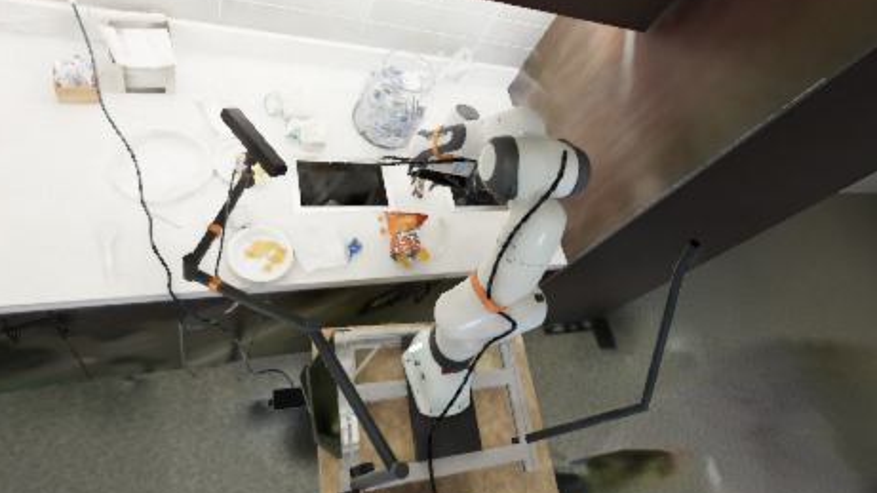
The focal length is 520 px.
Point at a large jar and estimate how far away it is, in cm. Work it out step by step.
Pixel: (383, 107)
Endpoints: (372, 144), (418, 53)
Size in the image = √((418 − 372)² + (144 − 53)²) = 102 px
True size ≈ 30.4 cm
Depth = focal length × true size ÷ size in the image = 520 × 30.4 ÷ 102 = 155.0 cm
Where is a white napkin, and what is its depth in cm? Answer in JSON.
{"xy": [307, 242], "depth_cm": 137.5}
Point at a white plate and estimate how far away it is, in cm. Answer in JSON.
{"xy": [236, 248], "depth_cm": 128.5}
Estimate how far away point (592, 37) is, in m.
1.608
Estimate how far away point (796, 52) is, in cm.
107.7
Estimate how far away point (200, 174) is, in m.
1.338
